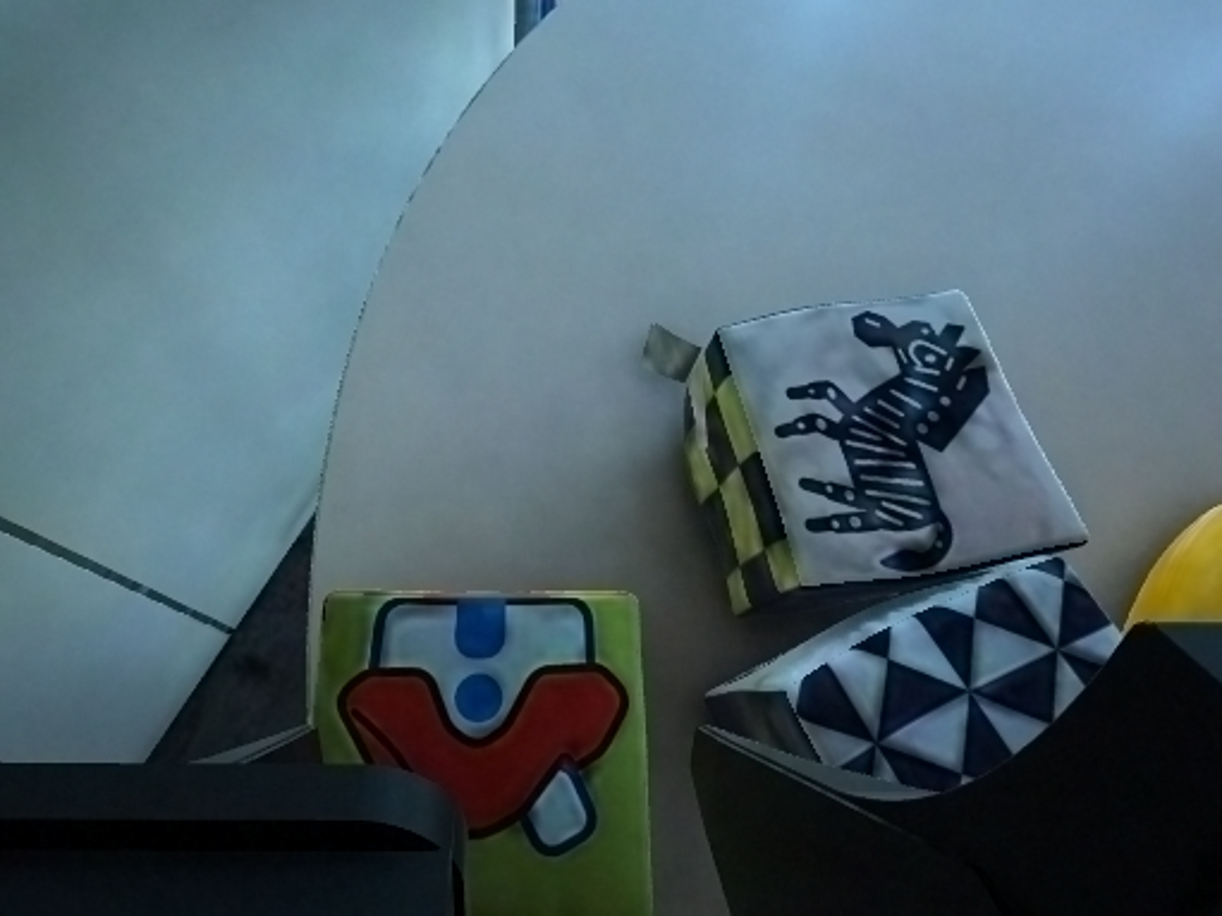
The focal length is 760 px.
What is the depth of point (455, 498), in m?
0.285
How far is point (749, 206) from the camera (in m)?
0.343
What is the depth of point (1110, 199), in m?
0.344
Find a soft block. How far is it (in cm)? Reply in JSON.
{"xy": [823, 493], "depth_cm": 20.0}
